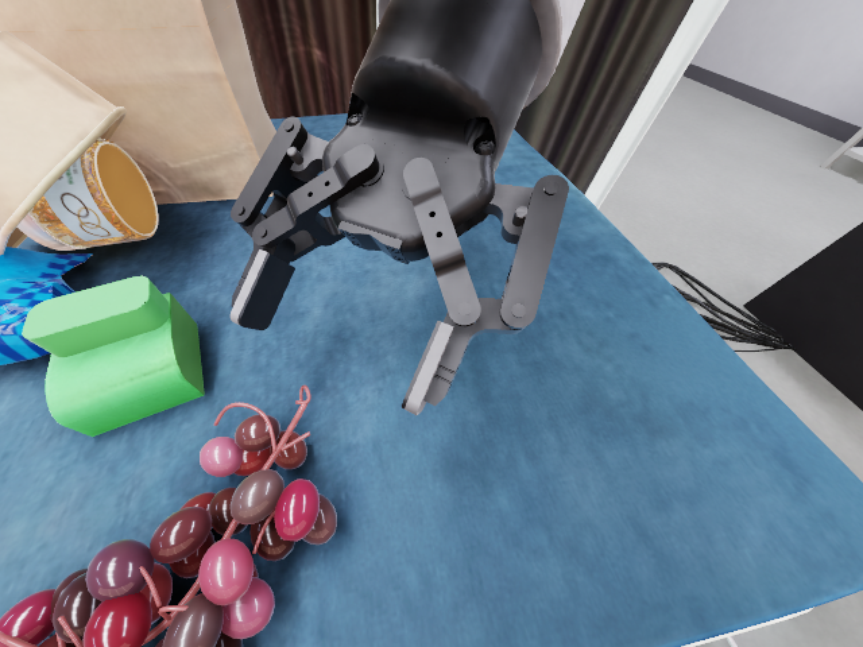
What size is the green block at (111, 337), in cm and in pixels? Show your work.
Actual size ≈ 8.1 cm
Endpoints: (94, 287), (141, 419)
Size in the image = √((141 - 94)² + (419 - 287)²) = 140 px
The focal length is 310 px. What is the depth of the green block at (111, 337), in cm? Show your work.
Distance = focal length · actual size / size in the image = 310 · 8.1 / 140 = 17.9 cm
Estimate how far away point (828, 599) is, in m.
0.138
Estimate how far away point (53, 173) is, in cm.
17.5
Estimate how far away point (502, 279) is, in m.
0.256
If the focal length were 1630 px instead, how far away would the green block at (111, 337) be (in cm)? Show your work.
Distance = focal length · actual size / size in the image = 1630 · 8.1 / 140 = 94.3 cm
